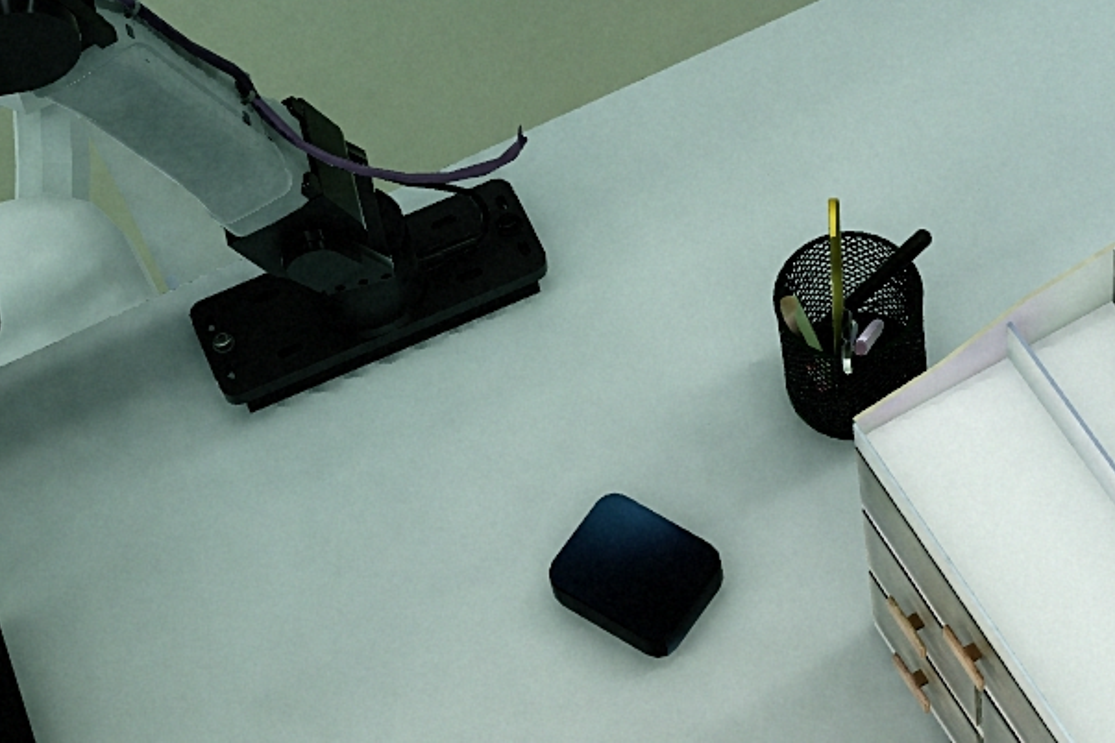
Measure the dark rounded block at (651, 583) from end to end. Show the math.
Real size ~ 8.3 cm
Edge pixels: (570, 536), (702, 613)
Size in pixels = sqrt((702 - 570)**2 + (613 - 536)**2) = 153 px
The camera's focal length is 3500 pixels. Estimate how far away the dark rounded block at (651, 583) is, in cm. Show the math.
Depth = focal length * real size / size in pixels = 3500 * 8.3 / 153 = 189.9 cm
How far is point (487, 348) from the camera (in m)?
1.999
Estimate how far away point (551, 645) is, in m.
1.895
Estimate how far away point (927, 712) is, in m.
1.811
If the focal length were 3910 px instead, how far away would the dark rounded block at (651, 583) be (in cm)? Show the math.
Depth = focal length * real size / size in pixels = 3910 * 8.3 / 153 = 212.1 cm
